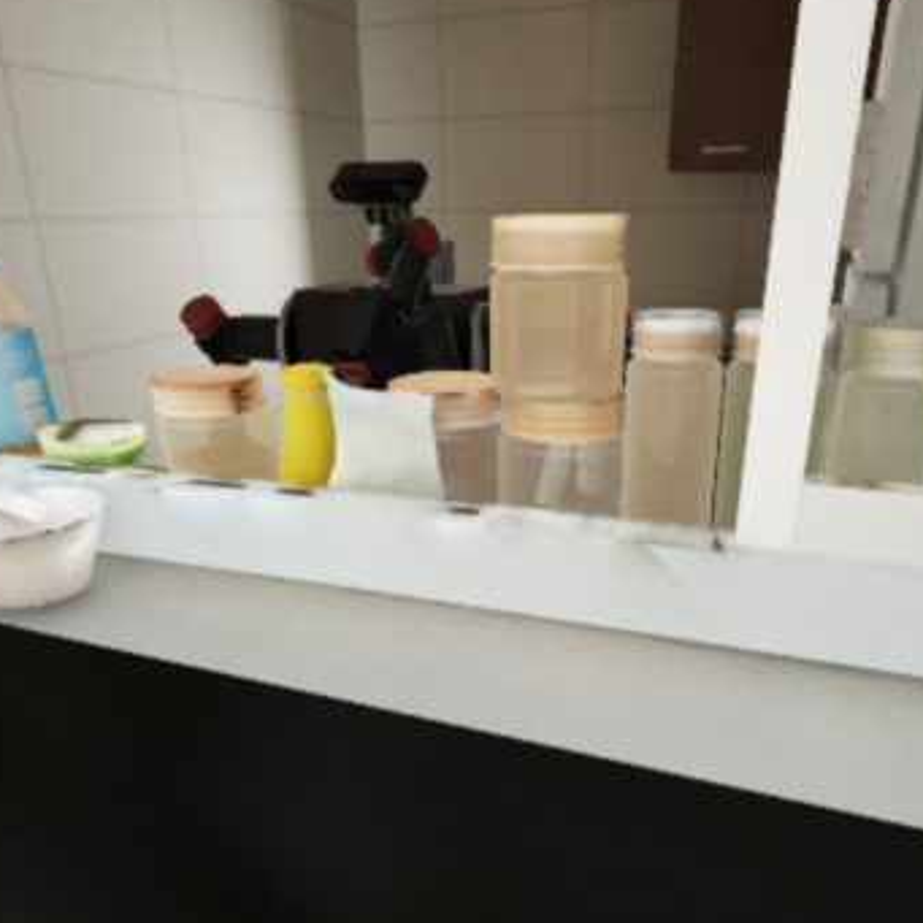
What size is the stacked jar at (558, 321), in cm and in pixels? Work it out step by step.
Real size ≈ 7.9 cm
Edges: (558, 213), (558, 402)
Size in pixels = 402 - 213 = 189 px
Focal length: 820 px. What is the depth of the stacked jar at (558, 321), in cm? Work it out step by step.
Depth = focal length × real size / size in pixels = 820 × 7.9 / 189 = 34.3 cm
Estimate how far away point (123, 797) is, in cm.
42.0
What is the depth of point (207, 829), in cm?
40.4
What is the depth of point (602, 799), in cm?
30.8
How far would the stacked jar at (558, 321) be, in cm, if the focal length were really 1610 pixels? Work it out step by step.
Depth = focal length × real size / size in pixels = 1610 × 7.9 / 189 = 67.3 cm
